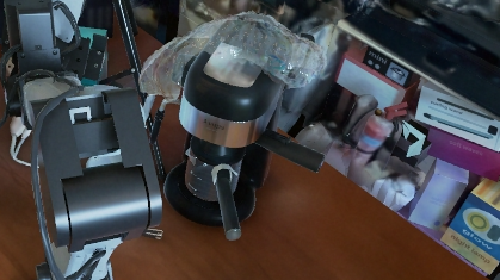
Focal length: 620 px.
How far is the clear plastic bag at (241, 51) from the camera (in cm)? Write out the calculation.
Actual size ≈ 26.0 cm
Endpoints: (143, 62), (318, 44)
Apparent size = sqrt((318 - 143)^2 + (62 - 44)^2) = 176 px
Depth = focal length * actual size / apparent size = 620 * 26.0 / 176 = 91.6 cm
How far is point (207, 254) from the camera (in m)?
0.964
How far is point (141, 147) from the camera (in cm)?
52.9
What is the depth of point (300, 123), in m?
2.739
